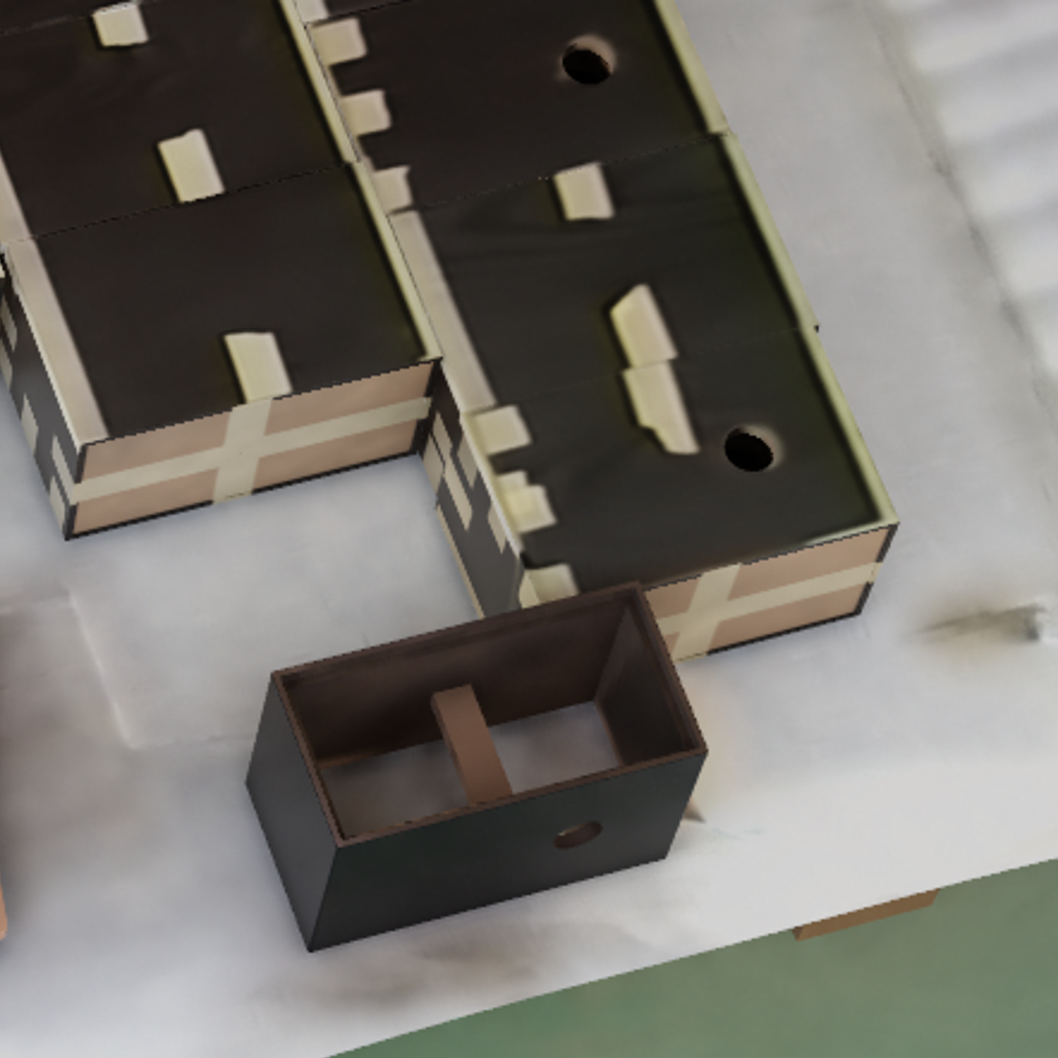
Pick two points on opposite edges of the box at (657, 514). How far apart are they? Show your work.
Real size: about 24.3 cm
Edge pixels: (457, 566), (873, 460)
Apparent size = sqrt((873 - 457)^2 + (566 - 460)^2) = 429 px
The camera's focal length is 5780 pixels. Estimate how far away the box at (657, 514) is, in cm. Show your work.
Distance = focal length * real size / apparent size = 5780 * 24.3 / 429 = 327.4 cm
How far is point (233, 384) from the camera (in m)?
3.22
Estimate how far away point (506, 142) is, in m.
3.31
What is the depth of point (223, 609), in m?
3.29
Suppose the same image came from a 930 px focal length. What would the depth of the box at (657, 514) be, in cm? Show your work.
Distance = focal length * real size / apparent size = 930 * 24.3 / 429 = 52.7 cm
